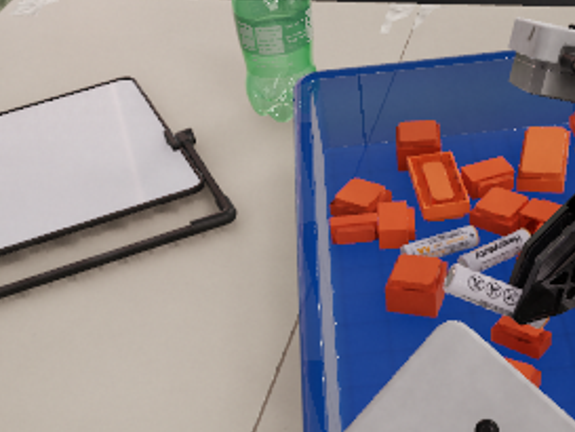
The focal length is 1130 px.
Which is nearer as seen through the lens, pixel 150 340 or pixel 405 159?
pixel 150 340

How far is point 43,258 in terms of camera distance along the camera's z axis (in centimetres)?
78.4

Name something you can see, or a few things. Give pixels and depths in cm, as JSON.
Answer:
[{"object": "green bottle", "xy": [287, 45], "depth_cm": 84.6}, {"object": "whiteboard", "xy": [43, 150], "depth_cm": 88.8}, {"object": "white battery", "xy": [500, 293], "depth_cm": 50.9}, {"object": "long orange block", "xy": [445, 199], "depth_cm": 75.6}]

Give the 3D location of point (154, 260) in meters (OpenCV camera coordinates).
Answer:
(-0.090, 0.030, 0.767)

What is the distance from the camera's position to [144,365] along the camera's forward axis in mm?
682

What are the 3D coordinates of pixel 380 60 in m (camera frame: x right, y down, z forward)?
(0.077, -0.130, 0.956)

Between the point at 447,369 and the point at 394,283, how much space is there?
0.43 metres

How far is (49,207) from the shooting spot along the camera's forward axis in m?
0.82

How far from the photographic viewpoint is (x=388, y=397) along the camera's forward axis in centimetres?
24.7

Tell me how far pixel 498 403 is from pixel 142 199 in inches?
23.35

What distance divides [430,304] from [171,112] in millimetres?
337

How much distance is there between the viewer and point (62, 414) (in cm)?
65.6

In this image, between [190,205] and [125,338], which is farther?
[190,205]

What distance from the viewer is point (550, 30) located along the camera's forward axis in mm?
461

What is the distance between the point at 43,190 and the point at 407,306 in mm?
305

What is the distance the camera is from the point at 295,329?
69.2 centimetres

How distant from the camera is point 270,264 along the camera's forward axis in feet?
2.46
